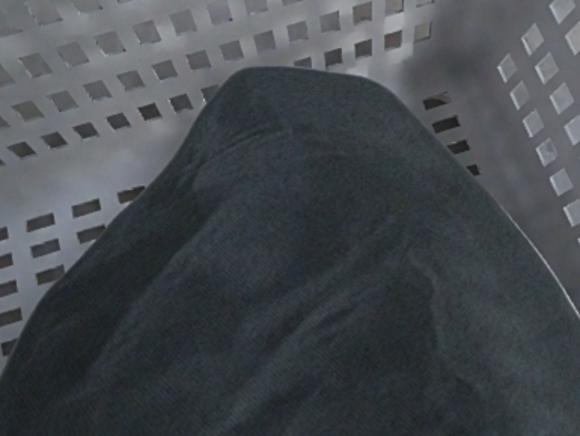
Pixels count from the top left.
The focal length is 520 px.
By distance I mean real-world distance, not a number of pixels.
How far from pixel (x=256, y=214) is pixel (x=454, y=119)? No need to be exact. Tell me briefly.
About 4 inches.
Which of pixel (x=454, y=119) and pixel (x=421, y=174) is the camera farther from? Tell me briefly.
Looks like pixel (x=454, y=119).
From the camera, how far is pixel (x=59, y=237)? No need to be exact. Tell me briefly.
About 7 inches from the camera.
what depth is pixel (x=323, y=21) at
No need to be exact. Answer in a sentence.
It's 8 inches away.
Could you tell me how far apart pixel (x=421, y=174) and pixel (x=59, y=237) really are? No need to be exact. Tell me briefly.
Estimated: 5 inches.
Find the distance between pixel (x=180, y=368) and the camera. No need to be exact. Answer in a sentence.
The camera is 4 inches from pixel (x=180, y=368).
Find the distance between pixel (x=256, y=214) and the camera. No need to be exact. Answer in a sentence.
The depth is 5 inches.
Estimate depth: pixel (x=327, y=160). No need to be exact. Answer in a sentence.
I'd say 5 inches.
